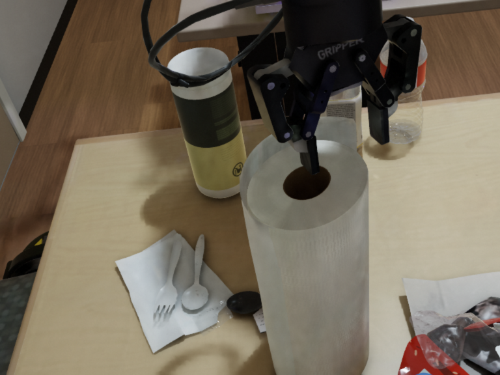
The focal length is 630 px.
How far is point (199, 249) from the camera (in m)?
0.878
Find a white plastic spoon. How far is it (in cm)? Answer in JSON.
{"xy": [196, 301], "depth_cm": 82.0}
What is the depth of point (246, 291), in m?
0.820
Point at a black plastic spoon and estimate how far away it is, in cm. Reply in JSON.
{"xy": [239, 304], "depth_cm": 81.2}
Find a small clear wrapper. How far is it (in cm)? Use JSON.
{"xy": [213, 322], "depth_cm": 79.0}
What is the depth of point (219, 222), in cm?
92.4
